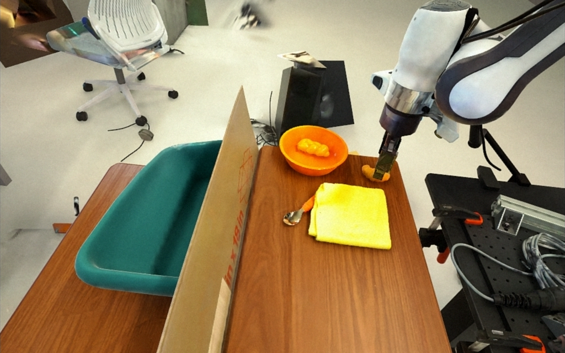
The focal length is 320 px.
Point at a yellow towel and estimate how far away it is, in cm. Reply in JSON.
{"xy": [331, 206], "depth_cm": 66.2}
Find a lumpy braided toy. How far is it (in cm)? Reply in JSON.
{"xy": [302, 145], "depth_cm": 78.8}
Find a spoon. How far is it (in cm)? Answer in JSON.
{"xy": [293, 217], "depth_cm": 65.4}
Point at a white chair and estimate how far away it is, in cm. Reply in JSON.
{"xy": [120, 27], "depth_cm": 171.2}
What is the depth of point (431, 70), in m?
0.53
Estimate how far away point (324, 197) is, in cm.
66.3
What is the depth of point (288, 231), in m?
0.63
